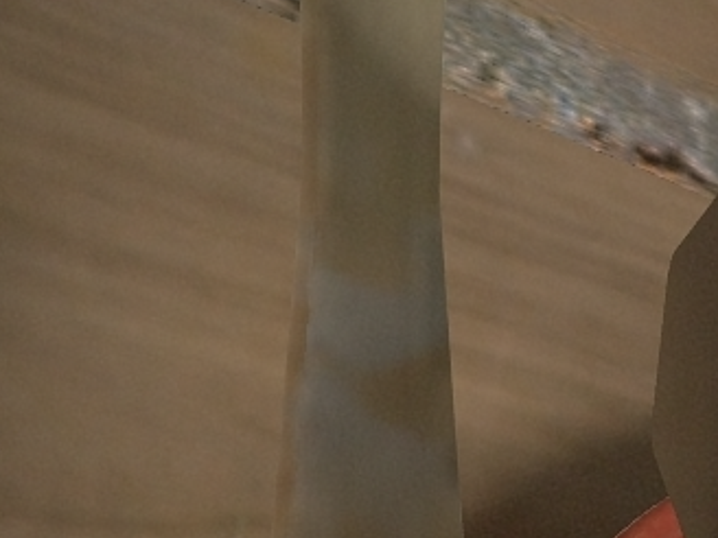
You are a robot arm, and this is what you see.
i need the depth for the wooden brush located at (338, 525)
Answer: ~8.8 centimetres
i need the depth for point (471, 219)
Answer: ~27.5 centimetres
i need the depth for point (16, 22)
Answer: ~23.0 centimetres
i need the depth for point (33, 232)
Answer: ~22.5 centimetres
i need the depth for point (449, 425)
Answer: ~9.1 centimetres
i need the depth for point (14, 368)
Answer: ~22.0 centimetres
How far is the wooden brush located at (338, 525) located from point (33, 232)?
Answer: ~14.5 centimetres
